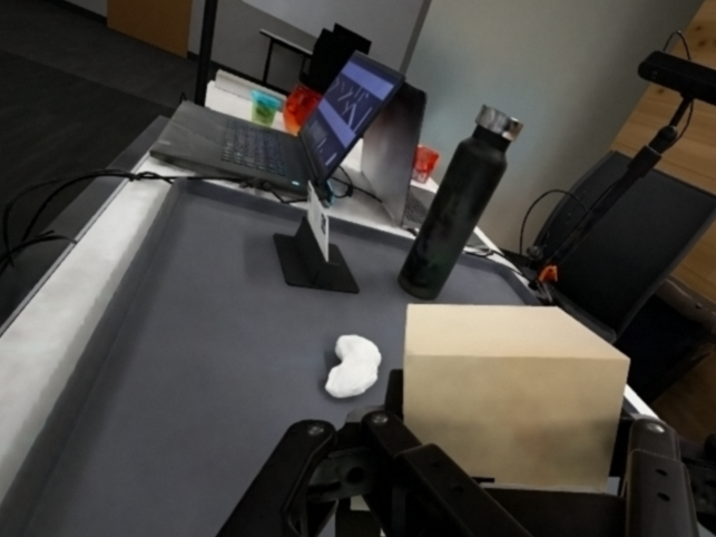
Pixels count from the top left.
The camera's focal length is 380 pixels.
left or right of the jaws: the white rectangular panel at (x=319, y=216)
left

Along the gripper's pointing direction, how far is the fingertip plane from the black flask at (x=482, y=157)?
35.1 cm

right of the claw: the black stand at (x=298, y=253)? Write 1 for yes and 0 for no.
0

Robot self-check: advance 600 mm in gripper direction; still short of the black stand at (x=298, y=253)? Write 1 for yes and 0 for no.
0

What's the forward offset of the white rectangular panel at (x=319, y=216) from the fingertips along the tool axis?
33.4 cm

